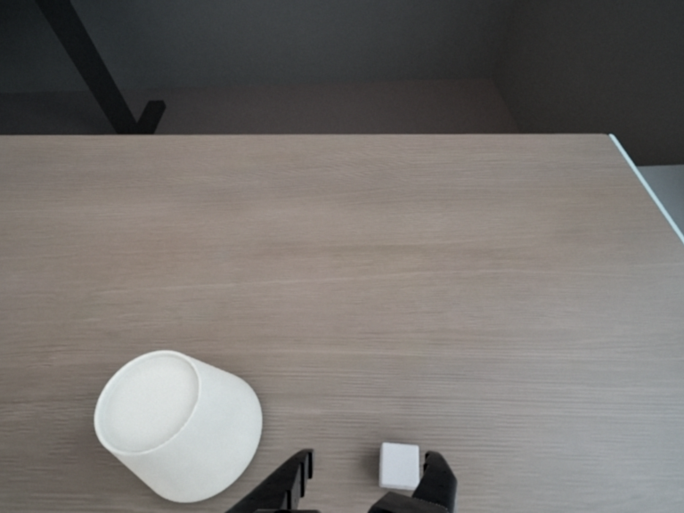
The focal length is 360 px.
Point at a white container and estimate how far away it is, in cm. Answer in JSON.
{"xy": [197, 444], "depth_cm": 16.9}
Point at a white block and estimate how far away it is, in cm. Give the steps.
Location: (401, 476)
Edge pixels: (380, 465), (418, 467)
Size in pixels = sqrt((418 - 380)**2 + (467 - 465)**2) = 38 px
True size ~ 2.0 cm
Depth = focal length * true size / size in pixels = 360 * 2.0 / 38 = 18.9 cm
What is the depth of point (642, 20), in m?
0.95
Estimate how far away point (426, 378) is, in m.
0.24
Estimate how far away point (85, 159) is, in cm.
37.8
